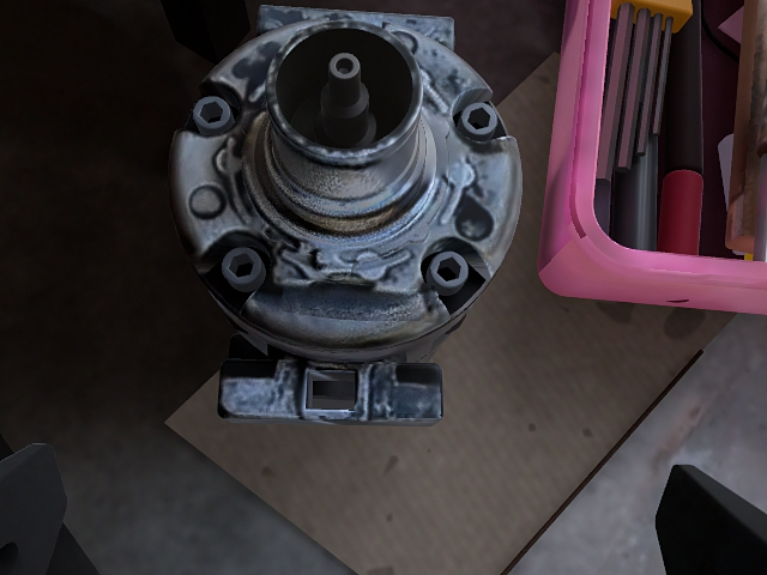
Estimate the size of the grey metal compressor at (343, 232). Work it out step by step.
Physical span ≈ 12.6 cm
Opposite edges: (340, 425), (348, 10)
Apparent span = sqrt((348 - 340)^2 + (425 - 10)^2) = 415 px
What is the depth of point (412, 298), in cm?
20.4
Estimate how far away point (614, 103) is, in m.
0.382
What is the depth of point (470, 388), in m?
0.381
